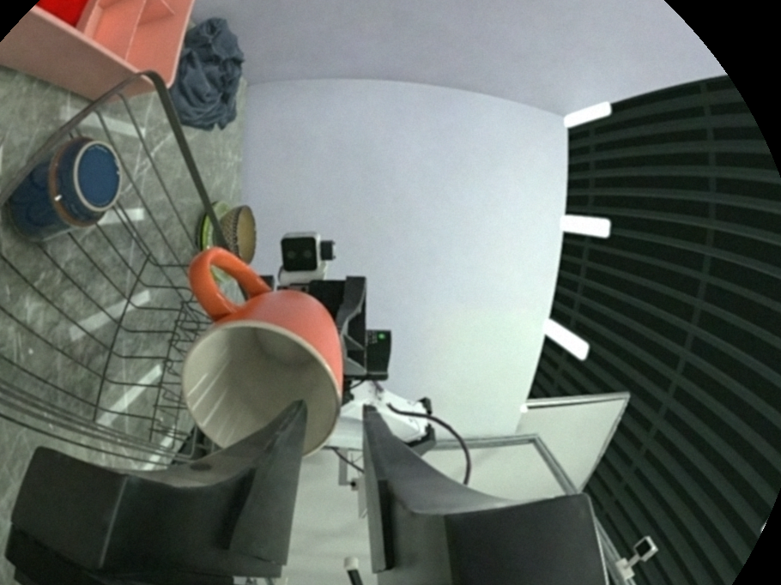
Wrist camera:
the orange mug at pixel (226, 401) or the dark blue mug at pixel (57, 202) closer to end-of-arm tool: orange mug
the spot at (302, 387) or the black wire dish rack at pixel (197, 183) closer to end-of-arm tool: spot at (302, 387)
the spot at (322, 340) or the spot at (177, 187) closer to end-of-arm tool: spot at (322, 340)
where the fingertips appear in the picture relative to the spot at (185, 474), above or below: above
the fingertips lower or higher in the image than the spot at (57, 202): lower
